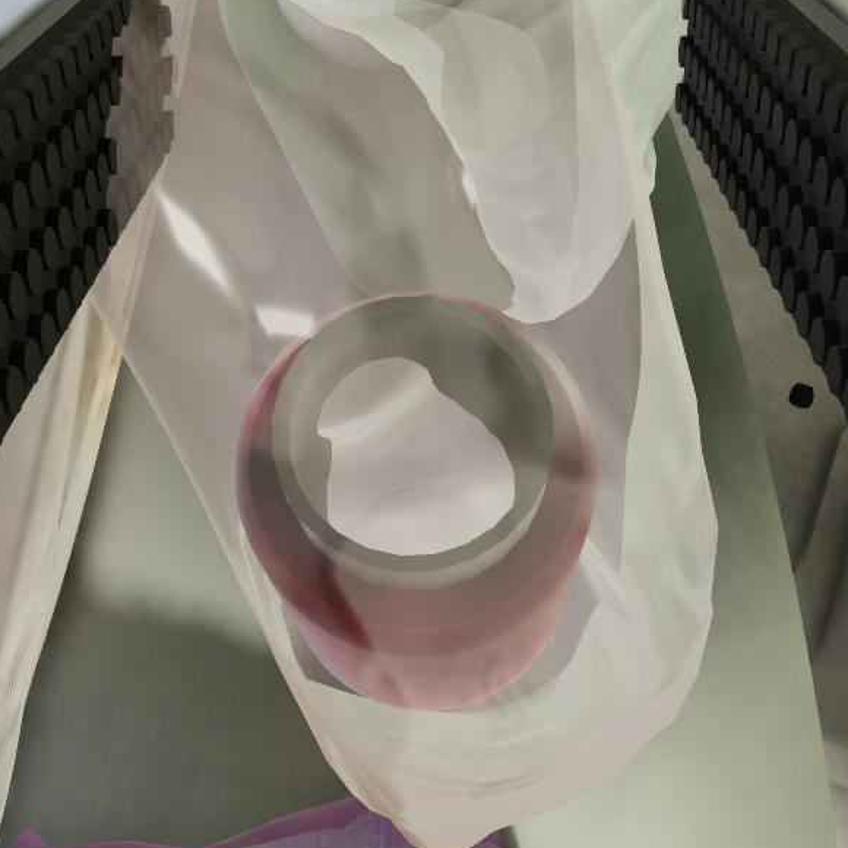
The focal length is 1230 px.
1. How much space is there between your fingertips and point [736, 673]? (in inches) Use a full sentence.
The distance separating point [736, 673] from the fingertips is 5.8 inches.
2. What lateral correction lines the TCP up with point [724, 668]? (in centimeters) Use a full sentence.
In the left-right direction, point [724, 668] is displaced from the claw by 5.6 centimeters to the right.
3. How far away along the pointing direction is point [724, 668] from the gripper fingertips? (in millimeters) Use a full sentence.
Looking down the gripper's axis, the fingertips are behind point [724, 668] by 42 millimeters.
